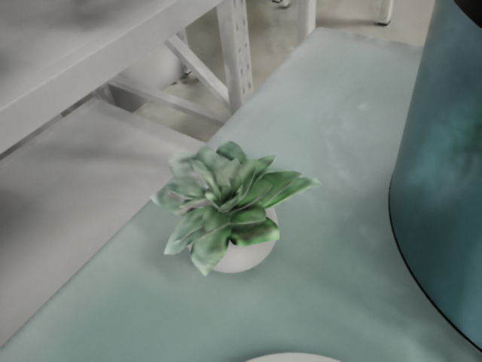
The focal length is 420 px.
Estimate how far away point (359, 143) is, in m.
0.39
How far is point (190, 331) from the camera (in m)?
0.28
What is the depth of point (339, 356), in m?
0.26
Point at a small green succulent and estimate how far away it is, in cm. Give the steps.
Position in the image: (239, 188)
Endpoints: (174, 177), (279, 238)
Apparent size = sqrt((279 - 174)**2 + (238 - 177)**2) = 121 px
True size ~ 8.0 cm
Depth = focal length * true size / apparent size = 420 * 8.0 / 121 = 27.8 cm
